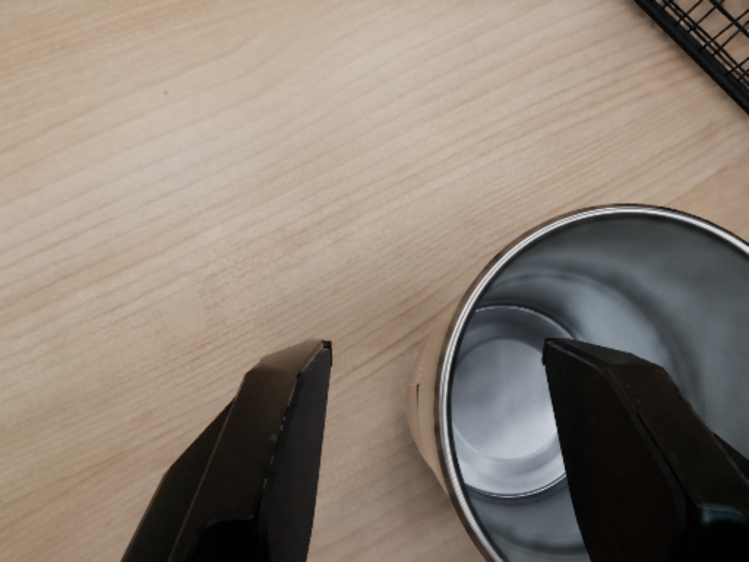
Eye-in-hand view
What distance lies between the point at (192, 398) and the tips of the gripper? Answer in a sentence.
The distance separating the point at (192, 398) from the fingertips is 9.8 cm.

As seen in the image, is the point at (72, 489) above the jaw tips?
No.

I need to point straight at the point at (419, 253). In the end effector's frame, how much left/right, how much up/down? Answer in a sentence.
In the gripper's frame, pointing the fingers straight at the point at (419, 253) calls for a shift of 0.3 cm left and 1.3 cm down.

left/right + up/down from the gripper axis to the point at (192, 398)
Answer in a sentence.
In the gripper's own frame, pointing the fingers straight at the point at (192, 398) calls for a shift of 7.2 cm left and 4.9 cm down.

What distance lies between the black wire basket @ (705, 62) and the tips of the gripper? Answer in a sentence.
The distance separating the black wire basket @ (705, 62) from the fingertips is 17.2 cm.

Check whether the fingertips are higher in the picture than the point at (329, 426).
Yes.

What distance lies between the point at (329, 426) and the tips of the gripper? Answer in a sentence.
The distance separating the point at (329, 426) from the fingertips is 7.9 cm.

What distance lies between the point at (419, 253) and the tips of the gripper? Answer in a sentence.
The distance separating the point at (419, 253) from the fingertips is 8.2 cm.

